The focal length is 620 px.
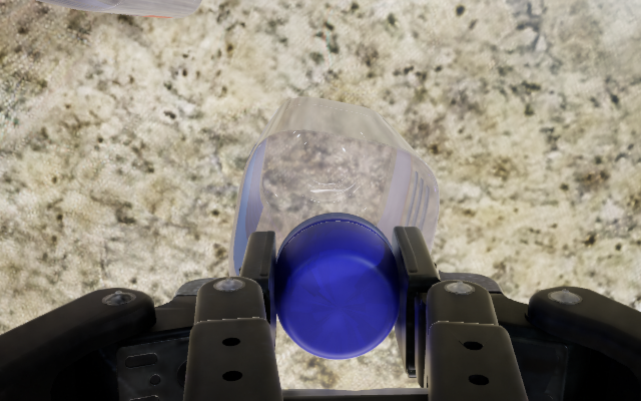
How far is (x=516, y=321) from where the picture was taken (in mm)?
112

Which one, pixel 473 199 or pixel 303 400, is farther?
pixel 473 199

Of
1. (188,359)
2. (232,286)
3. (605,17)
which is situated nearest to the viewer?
(188,359)

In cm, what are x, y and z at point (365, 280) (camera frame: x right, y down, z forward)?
(1.0, 1.8, 13.8)

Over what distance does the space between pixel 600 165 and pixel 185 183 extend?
238 mm

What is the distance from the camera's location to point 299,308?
0.457 feet

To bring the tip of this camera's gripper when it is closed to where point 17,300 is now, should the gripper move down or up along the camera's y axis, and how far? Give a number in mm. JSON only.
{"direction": "down", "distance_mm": 43}

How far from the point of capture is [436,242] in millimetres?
369

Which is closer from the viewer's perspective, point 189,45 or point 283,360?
point 189,45

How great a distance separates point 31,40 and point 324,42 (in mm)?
160

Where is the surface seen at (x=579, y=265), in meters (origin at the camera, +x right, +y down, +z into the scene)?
(0.154, 0.038, 0.372)

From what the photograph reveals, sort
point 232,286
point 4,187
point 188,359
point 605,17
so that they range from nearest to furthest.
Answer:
point 188,359 → point 232,286 → point 605,17 → point 4,187

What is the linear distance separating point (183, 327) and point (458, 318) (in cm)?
4.7

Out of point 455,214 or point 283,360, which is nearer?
point 455,214

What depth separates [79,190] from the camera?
1.189 ft

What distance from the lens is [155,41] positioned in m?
0.340

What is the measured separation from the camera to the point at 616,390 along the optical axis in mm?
107

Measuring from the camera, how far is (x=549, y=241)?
368mm

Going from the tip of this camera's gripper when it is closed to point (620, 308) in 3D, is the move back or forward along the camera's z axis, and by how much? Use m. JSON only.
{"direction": "back", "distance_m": 0.057}

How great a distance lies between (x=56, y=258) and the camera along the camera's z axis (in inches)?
14.70

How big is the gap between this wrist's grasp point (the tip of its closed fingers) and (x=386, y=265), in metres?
0.026

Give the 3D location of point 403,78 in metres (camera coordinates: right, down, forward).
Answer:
(0.046, -0.067, 0.345)

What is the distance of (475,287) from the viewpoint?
116 millimetres

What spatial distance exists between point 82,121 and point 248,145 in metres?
0.094

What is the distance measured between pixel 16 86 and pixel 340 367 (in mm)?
251

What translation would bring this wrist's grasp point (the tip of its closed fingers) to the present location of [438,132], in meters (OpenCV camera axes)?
(0.062, -0.056, 0.189)

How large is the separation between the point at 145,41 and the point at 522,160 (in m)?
0.220
